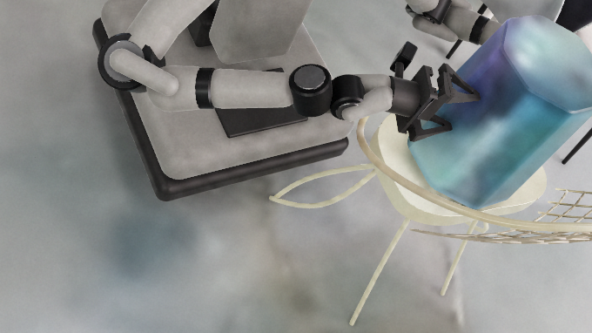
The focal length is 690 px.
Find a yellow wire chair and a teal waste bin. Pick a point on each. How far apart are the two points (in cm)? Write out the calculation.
Yellow wire chair: pixel (418, 191), depth ≈ 98.7 cm
Teal waste bin: pixel (516, 112), depth ≈ 104.7 cm
Difference across the image ≈ 19.5 cm
Depth difference = 104.7 - 98.7 = 6.0 cm
Total distance = √(difference across the image² + depth difference²) = √(19.5² + 6.0²) = 20.4 cm
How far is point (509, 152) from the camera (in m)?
1.108
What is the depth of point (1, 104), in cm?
151.9
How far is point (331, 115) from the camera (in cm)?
157.6
